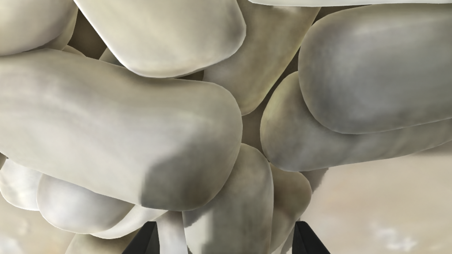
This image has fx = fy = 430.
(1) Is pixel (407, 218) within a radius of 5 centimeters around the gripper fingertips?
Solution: No.
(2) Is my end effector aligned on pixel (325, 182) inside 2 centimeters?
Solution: No.
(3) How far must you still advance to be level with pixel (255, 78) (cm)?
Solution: 0.9
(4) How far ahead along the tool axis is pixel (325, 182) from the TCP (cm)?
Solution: 3.4
